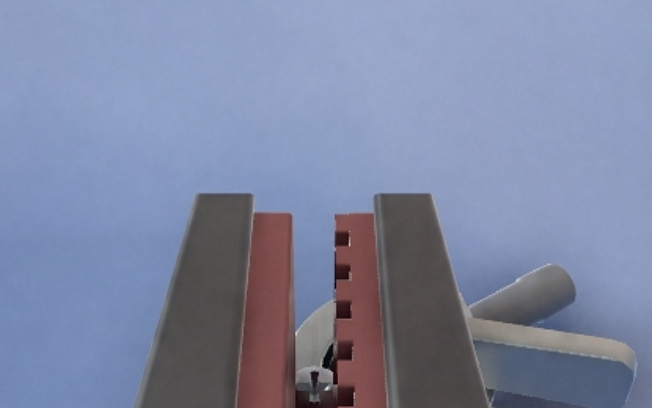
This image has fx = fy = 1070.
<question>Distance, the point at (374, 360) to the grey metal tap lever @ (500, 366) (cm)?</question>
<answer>3.4 centimetres</answer>
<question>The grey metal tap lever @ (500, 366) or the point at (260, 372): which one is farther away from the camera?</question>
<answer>the grey metal tap lever @ (500, 366)</answer>
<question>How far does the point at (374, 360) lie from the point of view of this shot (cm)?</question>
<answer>6.9 centimetres</answer>
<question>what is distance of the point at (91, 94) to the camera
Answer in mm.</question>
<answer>159 millimetres</answer>
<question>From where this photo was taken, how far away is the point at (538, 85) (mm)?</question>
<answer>159 millimetres</answer>
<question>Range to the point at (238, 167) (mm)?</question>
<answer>148 millimetres</answer>
